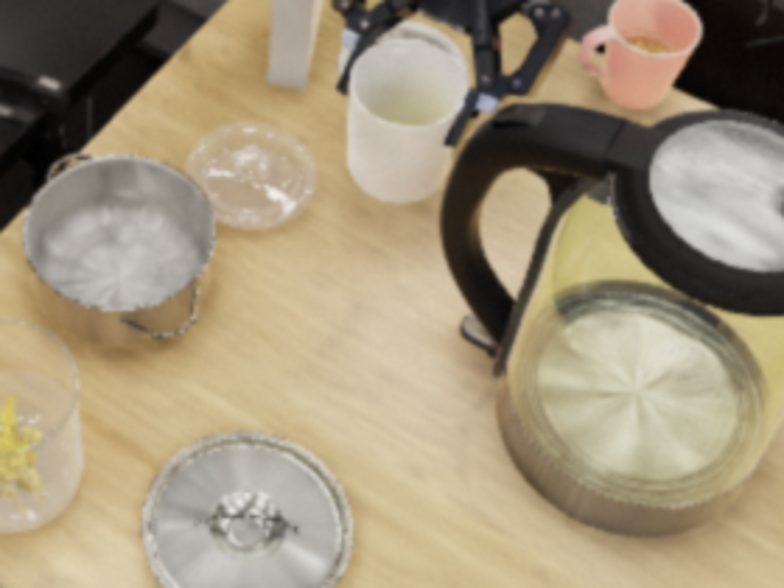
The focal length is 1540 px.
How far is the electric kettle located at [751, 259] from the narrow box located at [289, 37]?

41.3 centimeters or so.

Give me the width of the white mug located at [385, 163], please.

Looks like 6.2 centimeters.

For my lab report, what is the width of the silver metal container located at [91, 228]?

Roughly 12.0 centimeters.

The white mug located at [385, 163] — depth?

I'd say 95.4 centimeters.

